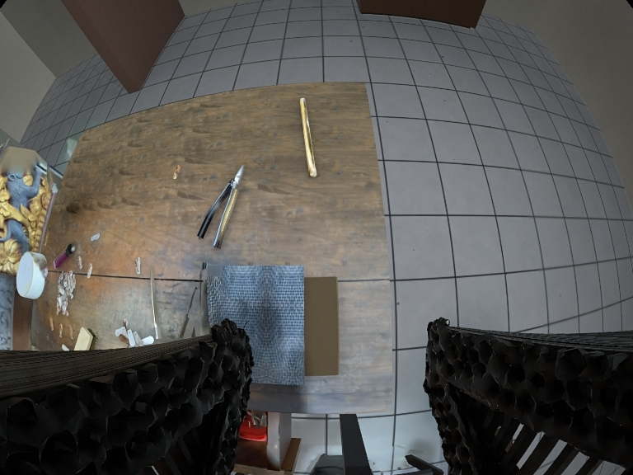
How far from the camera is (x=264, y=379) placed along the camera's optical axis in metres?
0.284

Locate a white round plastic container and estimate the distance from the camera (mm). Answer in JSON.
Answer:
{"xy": [30, 279], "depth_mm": 330}

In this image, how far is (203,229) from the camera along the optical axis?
372 millimetres

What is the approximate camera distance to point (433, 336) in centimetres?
6.0

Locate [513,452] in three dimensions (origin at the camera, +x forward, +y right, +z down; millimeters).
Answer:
(27, 34, 37)

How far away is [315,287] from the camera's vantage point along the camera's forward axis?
0.318m

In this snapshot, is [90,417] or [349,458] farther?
[349,458]

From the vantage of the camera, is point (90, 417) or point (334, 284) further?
point (334, 284)

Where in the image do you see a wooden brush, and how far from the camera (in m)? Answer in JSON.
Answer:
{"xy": [82, 342], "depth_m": 0.311}

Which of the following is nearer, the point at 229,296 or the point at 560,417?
the point at 560,417

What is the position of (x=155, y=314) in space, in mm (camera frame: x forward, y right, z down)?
(340, -240, 115)

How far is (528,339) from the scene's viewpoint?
0.103 feet

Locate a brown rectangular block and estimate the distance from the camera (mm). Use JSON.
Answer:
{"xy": [316, 301], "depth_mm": 313}

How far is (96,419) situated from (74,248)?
1.962ft

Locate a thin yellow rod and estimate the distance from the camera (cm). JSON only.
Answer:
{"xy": [306, 129], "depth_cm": 41.5}

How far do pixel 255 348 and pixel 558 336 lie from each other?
31.1 centimetres

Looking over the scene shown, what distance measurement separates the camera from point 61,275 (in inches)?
14.49

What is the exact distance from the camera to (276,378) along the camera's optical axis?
11.16 inches

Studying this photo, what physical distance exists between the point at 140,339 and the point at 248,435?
281 millimetres

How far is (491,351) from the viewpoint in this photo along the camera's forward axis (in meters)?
0.038
